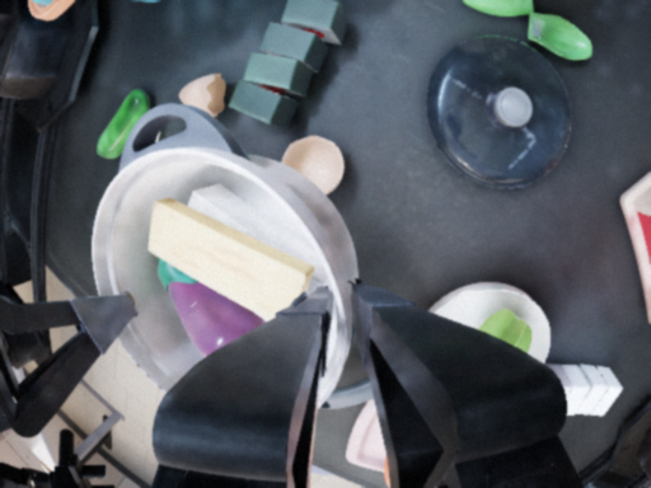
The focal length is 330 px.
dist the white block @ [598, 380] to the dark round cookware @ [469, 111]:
268 millimeters
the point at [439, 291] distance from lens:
250 millimeters
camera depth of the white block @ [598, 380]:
208 millimeters
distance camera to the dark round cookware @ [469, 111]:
192 millimeters
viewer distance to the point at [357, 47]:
209 millimeters
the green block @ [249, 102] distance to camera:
203 millimeters
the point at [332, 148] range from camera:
223 millimeters
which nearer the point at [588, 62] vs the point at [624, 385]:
the point at [588, 62]
